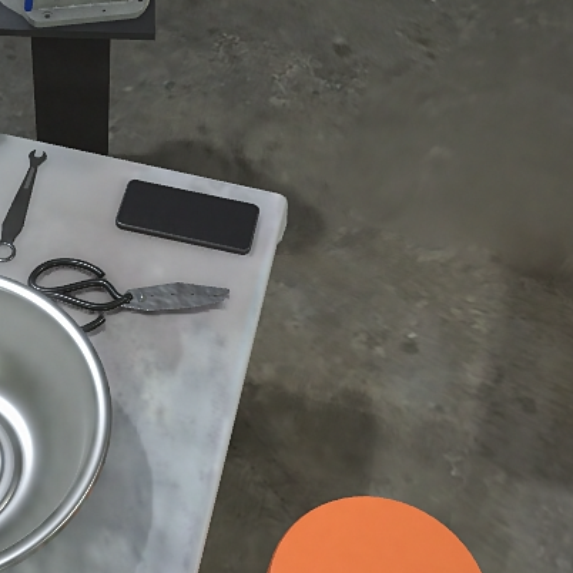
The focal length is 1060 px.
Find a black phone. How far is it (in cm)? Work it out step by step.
Position in the image: (136, 207)
Opposite edges: (121, 203), (254, 231)
Apparent span = √((254 − 121)² + (231 − 203)²) = 136 px
Physical span ≈ 16.5 cm
Distance from the camera = focal length × physical span / apparent span = 1060 × 16.5 / 136 = 128.6 cm
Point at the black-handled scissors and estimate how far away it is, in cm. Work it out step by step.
Position in the image: (186, 292)
Opposite edges: (29, 274), (195, 306)
Apparent span = √((195 − 29)² + (306 − 274)²) = 169 px
Physical span ≈ 19.4 cm
Distance from the camera = focal length × physical span / apparent span = 1060 × 19.4 / 169 = 121.7 cm
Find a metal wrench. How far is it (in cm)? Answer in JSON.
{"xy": [17, 223], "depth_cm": 126.7}
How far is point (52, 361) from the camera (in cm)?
109.5
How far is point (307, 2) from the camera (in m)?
2.247
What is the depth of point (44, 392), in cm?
111.3
